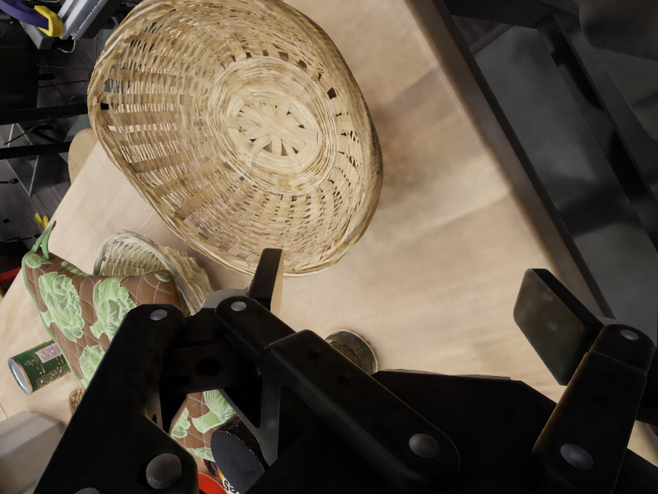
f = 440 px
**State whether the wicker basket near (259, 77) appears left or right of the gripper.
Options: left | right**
left

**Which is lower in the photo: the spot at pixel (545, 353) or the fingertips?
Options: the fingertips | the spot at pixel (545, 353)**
the spot at pixel (545, 353)

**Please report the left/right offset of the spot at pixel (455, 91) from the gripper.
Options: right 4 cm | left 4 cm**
right 4 cm

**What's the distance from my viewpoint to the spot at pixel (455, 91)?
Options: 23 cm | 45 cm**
23 cm

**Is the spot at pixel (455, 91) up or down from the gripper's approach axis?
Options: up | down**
up

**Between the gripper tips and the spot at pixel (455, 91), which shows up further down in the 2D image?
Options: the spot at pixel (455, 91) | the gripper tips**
the gripper tips

